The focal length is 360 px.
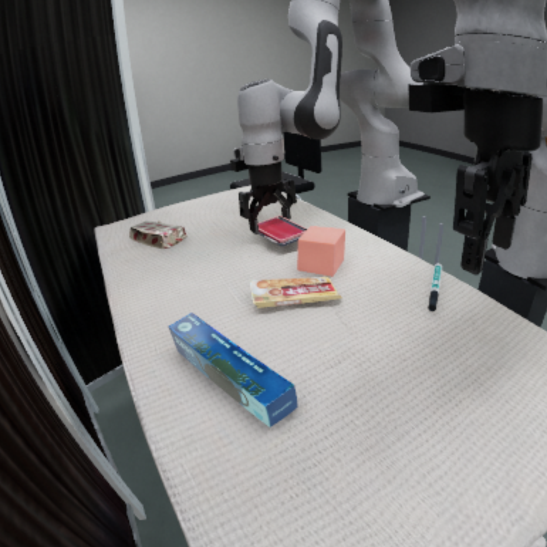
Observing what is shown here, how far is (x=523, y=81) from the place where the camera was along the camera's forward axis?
0.675 ft

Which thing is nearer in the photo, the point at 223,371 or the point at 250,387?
the point at 250,387

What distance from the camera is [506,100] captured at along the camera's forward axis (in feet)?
0.735

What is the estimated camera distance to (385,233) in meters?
1.035

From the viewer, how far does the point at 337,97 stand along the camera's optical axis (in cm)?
66.4

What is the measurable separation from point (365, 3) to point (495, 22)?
702 mm

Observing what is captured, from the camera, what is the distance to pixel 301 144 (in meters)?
1.968

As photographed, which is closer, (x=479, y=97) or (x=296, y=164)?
(x=479, y=97)

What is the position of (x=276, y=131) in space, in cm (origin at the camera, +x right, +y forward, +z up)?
(0.8, 72.0, 29.7)

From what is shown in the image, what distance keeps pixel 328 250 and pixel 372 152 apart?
44.5 centimetres

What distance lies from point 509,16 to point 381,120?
77.7 centimetres

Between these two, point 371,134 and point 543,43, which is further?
point 371,134

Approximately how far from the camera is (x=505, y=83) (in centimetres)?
21.3

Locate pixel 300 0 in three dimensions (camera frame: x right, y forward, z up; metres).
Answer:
(0.064, 0.620, 0.579)

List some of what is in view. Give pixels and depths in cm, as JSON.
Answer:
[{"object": "salmon pink cube", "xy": [314, 250], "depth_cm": 67.9}, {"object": "yellow snack box", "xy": [269, 293], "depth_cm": 61.8}, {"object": "blue cookie box", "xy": [272, 402], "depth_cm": 37.9}, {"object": "silver foil snack bag", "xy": [168, 236], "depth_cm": 85.6}]

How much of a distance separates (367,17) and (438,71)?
663mm

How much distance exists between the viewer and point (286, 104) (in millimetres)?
699

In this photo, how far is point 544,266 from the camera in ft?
1.948
